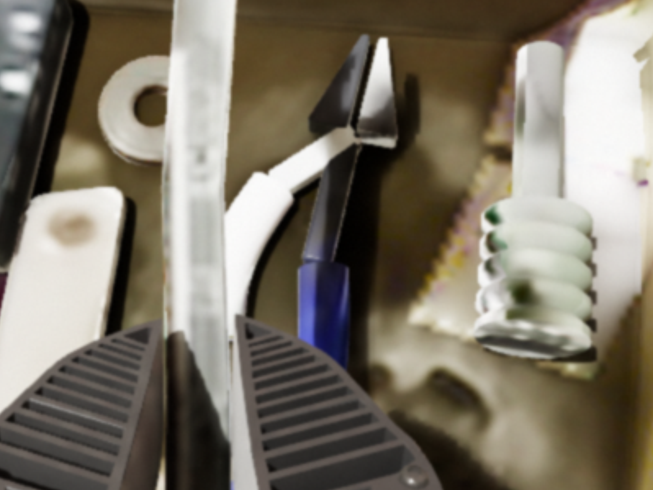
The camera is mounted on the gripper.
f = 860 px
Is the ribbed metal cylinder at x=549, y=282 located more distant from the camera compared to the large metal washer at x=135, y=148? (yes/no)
no

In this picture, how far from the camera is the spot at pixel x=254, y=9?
28 cm

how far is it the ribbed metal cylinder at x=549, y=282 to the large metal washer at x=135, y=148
13 cm

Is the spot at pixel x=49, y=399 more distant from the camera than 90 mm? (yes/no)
yes

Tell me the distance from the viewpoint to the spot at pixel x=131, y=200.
27 cm

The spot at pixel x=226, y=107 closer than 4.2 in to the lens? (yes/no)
no

